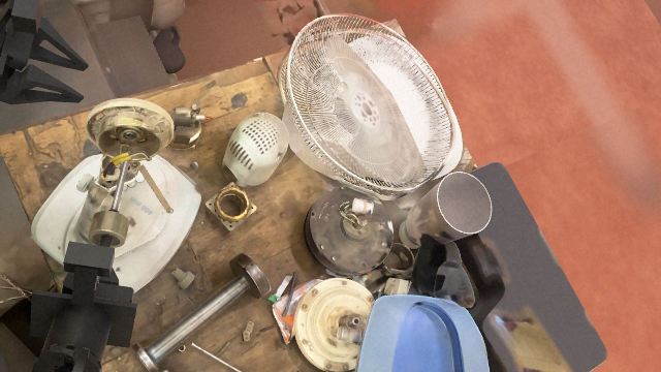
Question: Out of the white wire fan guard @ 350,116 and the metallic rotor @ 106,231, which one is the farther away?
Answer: The white wire fan guard.

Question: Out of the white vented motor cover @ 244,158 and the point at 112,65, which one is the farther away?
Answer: The point at 112,65.

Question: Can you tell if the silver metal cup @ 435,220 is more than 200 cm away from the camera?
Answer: No.

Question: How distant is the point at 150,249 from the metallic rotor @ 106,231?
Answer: 35.8 cm.

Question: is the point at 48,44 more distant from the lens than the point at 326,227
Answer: Yes.

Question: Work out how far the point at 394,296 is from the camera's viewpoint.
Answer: 109.6 cm.

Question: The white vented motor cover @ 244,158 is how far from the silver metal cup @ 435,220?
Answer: 36.5 cm.

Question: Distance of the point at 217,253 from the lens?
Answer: 112.6 cm.

